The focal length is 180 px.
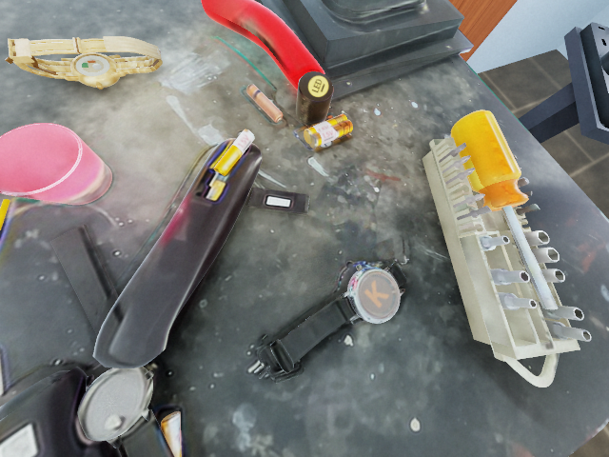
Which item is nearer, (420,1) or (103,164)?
(103,164)

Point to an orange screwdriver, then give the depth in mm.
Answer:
(490, 169), 146 mm

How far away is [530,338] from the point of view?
130 mm

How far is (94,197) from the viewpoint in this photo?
0.147m

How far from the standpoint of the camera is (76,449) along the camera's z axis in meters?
0.095

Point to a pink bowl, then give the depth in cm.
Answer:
(45,176), 14.5 cm

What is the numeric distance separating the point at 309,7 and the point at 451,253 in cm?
31.0

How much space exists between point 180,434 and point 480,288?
0.771ft

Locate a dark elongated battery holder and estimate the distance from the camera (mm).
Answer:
(183, 254), 124 mm

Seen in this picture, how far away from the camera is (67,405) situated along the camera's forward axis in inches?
3.99

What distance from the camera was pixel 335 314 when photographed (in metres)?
0.138

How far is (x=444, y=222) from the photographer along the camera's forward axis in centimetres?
17.3

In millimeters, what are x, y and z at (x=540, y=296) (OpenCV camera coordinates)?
(171, 49, 130)

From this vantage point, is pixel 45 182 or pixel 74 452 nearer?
pixel 74 452

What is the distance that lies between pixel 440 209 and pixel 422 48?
0.765 ft

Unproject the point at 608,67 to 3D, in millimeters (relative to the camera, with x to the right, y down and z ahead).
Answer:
(390, -207, 230)

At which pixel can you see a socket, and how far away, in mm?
(507, 278), 131 mm

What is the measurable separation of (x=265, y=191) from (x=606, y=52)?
0.502 meters

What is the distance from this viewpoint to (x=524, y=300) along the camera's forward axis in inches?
4.86

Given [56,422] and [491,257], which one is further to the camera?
[491,257]

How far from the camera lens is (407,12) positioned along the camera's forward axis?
224 millimetres
